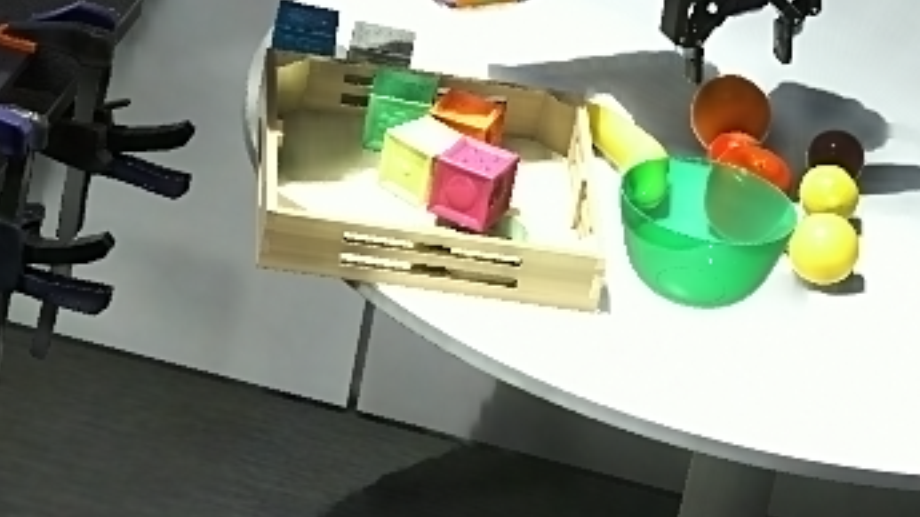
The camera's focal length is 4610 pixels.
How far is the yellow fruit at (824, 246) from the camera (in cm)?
380.8
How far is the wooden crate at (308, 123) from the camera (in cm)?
381.1
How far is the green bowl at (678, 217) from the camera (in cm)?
376.9
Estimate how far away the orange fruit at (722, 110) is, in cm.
408.5
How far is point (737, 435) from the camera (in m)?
3.62
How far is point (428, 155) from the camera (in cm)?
381.4
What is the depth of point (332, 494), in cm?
481.4
